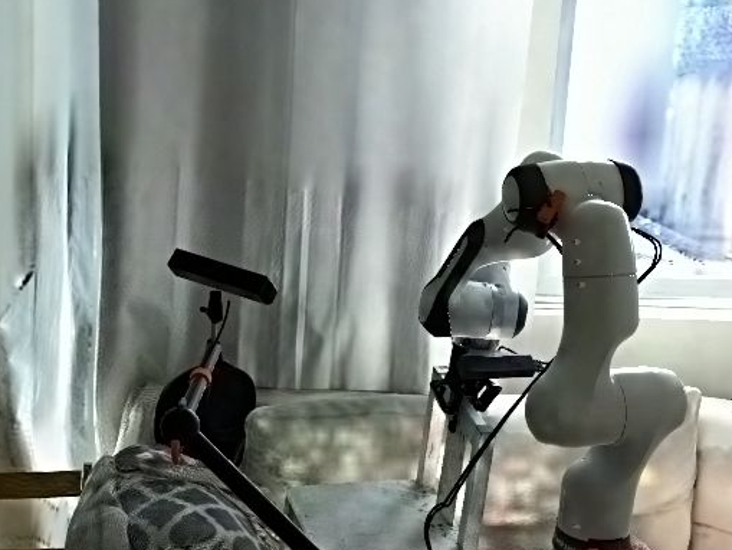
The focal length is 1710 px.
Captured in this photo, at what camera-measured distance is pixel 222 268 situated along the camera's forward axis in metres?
2.472

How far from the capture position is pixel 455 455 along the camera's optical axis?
3111mm

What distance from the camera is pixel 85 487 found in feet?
10.753

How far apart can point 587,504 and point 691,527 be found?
46.34 inches

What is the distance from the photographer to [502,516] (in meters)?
3.464

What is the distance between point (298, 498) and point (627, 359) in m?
0.950

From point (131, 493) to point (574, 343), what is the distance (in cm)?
108.3

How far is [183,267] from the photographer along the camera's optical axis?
8.183 feet

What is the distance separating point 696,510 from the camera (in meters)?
3.583

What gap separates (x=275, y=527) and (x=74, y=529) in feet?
3.270

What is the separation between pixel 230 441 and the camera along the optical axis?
3.419 metres

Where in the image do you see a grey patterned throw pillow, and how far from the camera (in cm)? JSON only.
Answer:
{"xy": [184, 511], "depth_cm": 310.3}

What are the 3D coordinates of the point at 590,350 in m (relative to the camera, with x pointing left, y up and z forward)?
(-0.323, -0.109, 2.451)

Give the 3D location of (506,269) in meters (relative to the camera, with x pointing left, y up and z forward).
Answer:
(-0.242, 0.009, 2.932)

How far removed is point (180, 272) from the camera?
251.0 cm

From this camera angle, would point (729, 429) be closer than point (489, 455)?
No
